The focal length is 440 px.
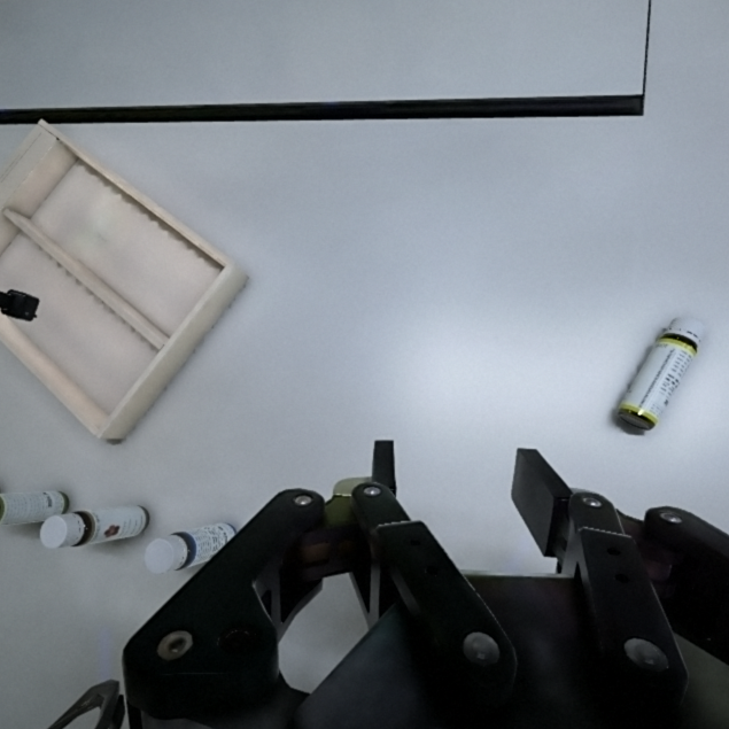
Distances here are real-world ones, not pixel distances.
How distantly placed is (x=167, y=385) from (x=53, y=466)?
128 millimetres

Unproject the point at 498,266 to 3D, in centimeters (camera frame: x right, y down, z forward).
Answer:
(10.7, -7.7, 34.6)

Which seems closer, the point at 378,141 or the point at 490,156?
the point at 490,156

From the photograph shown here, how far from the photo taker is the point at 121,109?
485 millimetres

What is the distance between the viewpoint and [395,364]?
347 mm

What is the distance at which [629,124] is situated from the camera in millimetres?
348

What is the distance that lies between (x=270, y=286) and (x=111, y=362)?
162 mm

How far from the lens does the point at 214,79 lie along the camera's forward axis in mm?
460

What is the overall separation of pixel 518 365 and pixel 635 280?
10.6 cm

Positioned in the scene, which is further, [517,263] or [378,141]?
[378,141]

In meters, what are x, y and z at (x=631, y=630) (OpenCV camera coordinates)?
(0.044, 0.044, 0.069)

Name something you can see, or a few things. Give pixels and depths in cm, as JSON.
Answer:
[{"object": "white vial", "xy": [662, 356], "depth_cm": 28.2}, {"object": "beige tray", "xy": [76, 218], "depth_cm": 45.9}]

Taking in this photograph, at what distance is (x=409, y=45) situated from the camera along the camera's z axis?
1.359 feet

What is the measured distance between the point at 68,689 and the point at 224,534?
18.8cm

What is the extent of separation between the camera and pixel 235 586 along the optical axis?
0.272ft

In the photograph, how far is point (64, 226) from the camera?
0.46 m

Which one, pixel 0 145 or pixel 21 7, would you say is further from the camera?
pixel 21 7

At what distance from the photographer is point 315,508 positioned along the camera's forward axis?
110 mm
